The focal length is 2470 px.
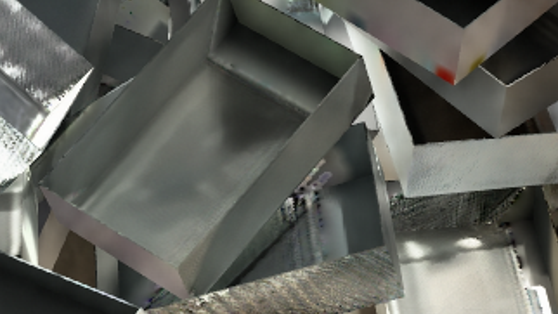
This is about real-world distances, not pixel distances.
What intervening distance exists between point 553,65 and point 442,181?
11.2cm

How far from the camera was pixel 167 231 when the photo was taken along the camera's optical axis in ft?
5.582

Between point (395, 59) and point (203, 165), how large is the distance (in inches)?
6.16

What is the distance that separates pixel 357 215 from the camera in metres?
1.726

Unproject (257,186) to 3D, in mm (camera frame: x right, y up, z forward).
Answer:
(-15, -20, 1657)

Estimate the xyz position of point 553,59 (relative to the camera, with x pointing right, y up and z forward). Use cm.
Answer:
(18.8, 6.7, 169.1)

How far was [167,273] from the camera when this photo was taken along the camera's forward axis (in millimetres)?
1644

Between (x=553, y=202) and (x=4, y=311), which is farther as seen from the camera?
(x=553, y=202)

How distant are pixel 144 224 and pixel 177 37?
135 mm

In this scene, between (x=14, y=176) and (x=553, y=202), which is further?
(x=553, y=202)

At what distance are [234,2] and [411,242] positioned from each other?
21.3cm

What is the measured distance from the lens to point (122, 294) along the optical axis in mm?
1739

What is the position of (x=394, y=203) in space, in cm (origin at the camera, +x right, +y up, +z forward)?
(8.3, -3.4, 176.6)

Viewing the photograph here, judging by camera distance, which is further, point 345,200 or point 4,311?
point 345,200

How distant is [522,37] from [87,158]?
32.5 centimetres

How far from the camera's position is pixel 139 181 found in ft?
5.674

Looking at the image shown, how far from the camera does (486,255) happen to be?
1.763 m

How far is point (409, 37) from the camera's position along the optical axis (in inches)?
65.63

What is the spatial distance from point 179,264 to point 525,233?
26.5cm

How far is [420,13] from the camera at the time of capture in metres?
1.648

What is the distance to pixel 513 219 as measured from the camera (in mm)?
1788
